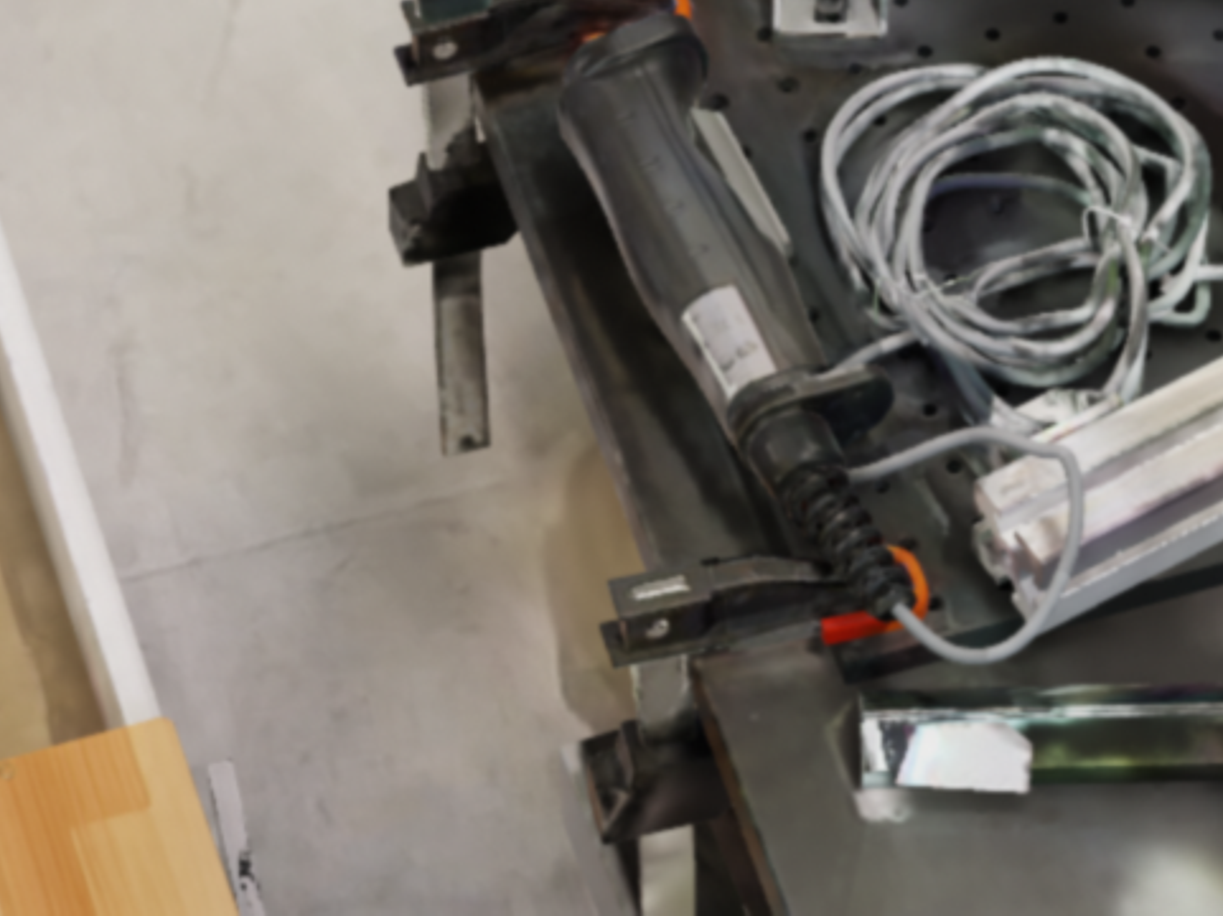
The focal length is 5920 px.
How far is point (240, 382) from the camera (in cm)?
291.3
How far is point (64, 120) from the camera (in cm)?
302.3
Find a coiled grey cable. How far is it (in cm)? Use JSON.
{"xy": [1076, 108], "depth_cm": 202.4}
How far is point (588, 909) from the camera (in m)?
2.71
